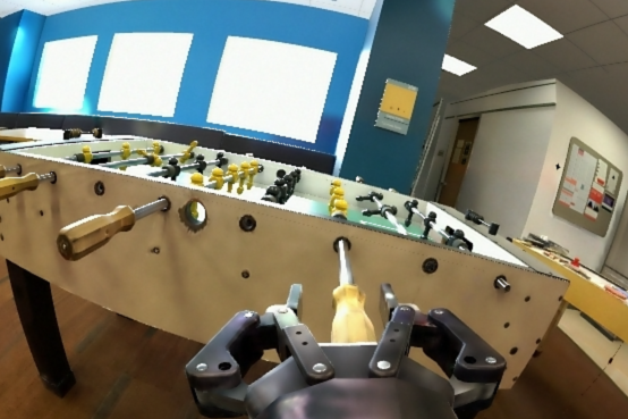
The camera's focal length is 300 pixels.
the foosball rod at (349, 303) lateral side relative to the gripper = right
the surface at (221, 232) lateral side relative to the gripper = left
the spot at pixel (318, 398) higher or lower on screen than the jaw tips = lower
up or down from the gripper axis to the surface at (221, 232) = down
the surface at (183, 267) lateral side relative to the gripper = left
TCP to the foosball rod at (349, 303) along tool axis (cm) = 4.9
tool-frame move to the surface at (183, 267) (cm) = left: 25.8, down: 7.7, forward: 25.3
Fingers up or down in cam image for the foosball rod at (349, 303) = down
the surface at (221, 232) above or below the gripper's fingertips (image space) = above
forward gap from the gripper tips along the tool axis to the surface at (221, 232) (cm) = 24.9
